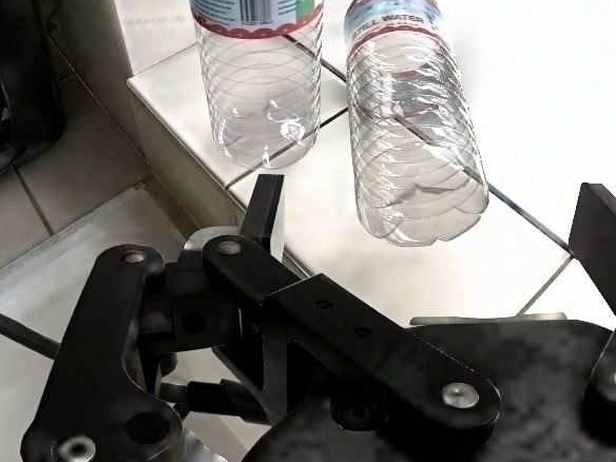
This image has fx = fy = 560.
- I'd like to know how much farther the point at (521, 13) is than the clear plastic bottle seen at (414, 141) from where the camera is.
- Estimated 6.1 inches.
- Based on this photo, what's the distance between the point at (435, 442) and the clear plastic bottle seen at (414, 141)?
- I get 7.3 inches.
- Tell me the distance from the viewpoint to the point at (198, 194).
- 14.1 inches or so.
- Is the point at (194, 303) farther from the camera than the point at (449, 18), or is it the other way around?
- Looks like the point at (449, 18).
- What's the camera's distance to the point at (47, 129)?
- Depth: 16.8 inches.
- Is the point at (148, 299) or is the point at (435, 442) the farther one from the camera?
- The point at (148, 299) is the more distant one.
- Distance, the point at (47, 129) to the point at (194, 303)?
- I'd say 15.1 inches.
